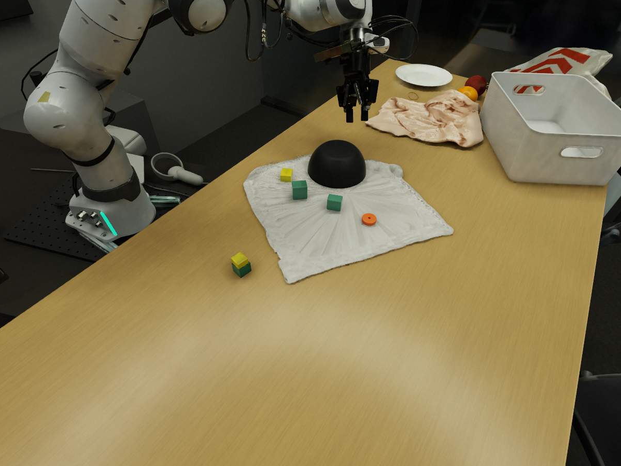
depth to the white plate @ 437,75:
151 centimeters
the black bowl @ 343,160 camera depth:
96 centimeters
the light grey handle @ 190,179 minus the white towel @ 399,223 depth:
22 centimeters
